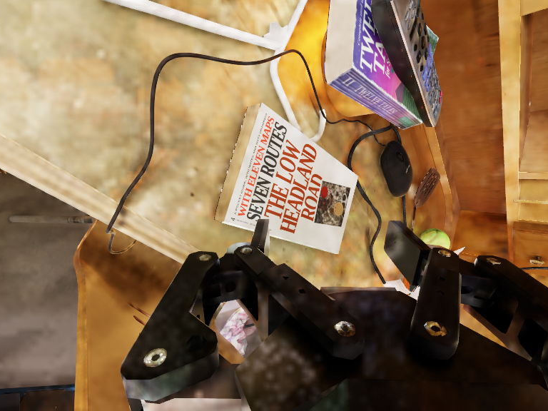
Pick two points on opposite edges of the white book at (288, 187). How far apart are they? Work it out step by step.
True span ≈ 10.5 cm
Endpoints: (275, 237), (303, 134)
Span in the image = √((303 - 275)² + (237 - 134)²) = 107 px
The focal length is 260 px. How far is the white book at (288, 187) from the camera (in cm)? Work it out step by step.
Distance = focal length × true span / span in the image = 260 × 10.5 / 107 = 25.5 cm
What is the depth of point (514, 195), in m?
0.471
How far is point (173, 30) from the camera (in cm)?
18.5
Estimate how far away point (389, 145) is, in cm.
42.2
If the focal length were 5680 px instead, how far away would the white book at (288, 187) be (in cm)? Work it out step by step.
Distance = focal length × true span / span in the image = 5680 × 10.5 / 107 = 557.4 cm
